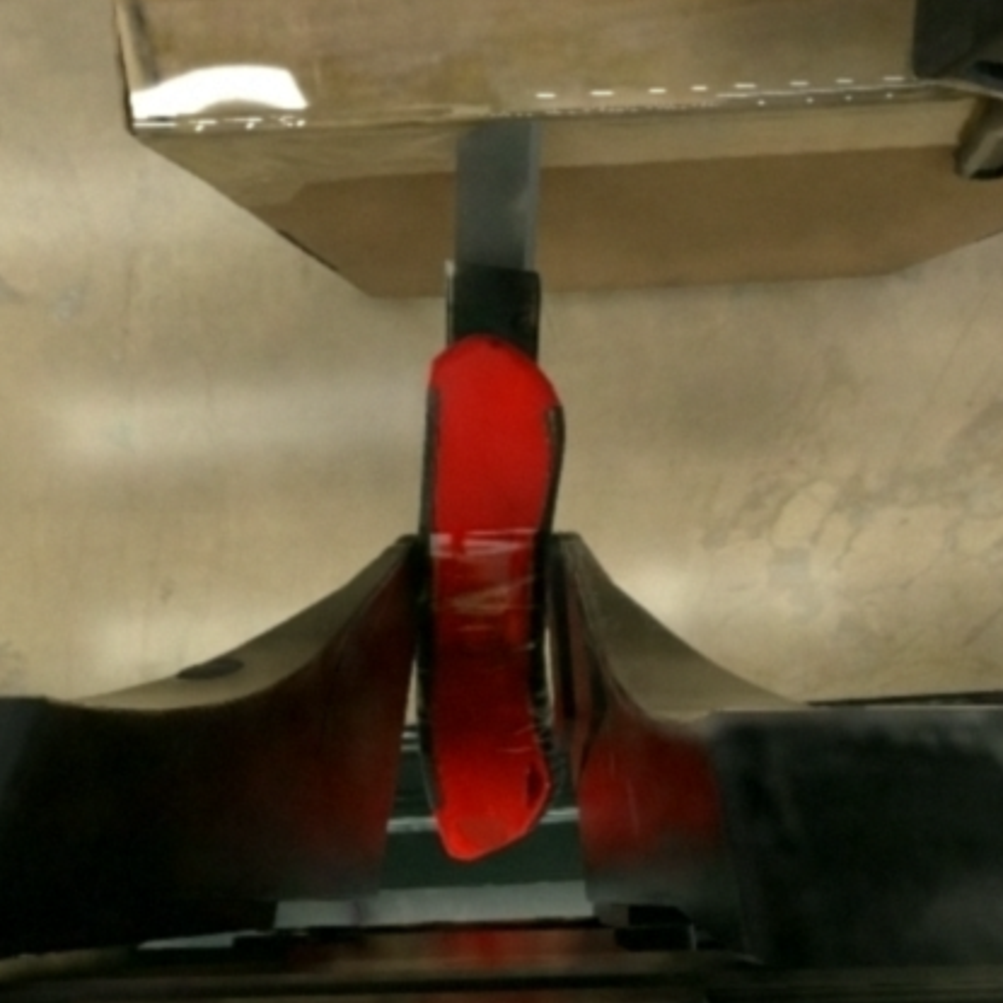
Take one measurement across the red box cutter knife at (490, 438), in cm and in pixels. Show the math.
Physical span ~ 18.1 cm
Opposite edges: (488, 852), (493, 121)
Span in pixels = sqrt((493 - 488)**2 + (852 - 121)**2) = 731 px
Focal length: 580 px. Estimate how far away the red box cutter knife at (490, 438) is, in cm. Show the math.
Depth = focal length * physical span / span in pixels = 580 * 18.1 / 731 = 14.4 cm
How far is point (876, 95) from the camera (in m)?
0.114
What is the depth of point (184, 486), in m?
0.316
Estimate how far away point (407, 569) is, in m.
0.131
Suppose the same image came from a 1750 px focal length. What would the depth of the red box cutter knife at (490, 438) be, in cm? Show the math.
Depth = focal length * physical span / span in pixels = 1750 * 18.1 / 731 = 43.3 cm
